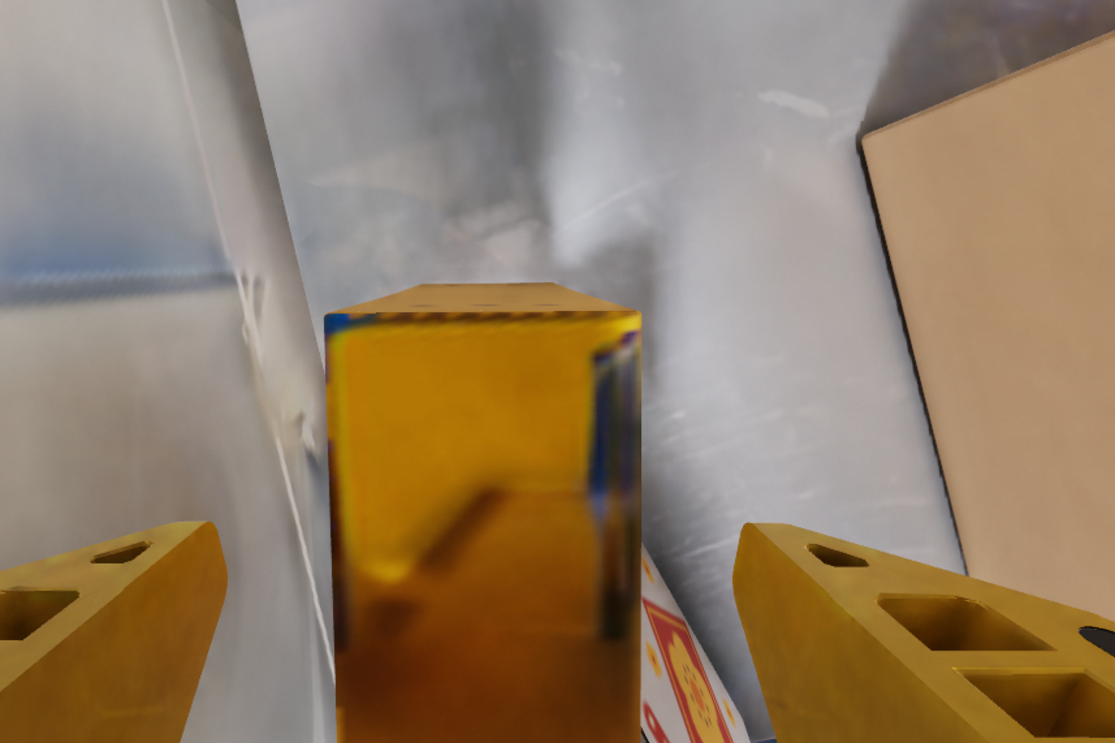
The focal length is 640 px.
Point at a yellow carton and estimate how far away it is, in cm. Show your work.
Location: (498, 450)
Opposite edges: (331, 582), (641, 582)
Span in the image = 641 - 331 = 310 px
True span ≈ 5.7 cm
Depth = focal length · true span / span in the image = 640 · 5.7 / 310 = 11.8 cm
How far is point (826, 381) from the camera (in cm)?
27.2
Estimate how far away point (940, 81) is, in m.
0.263
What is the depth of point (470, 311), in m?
0.115
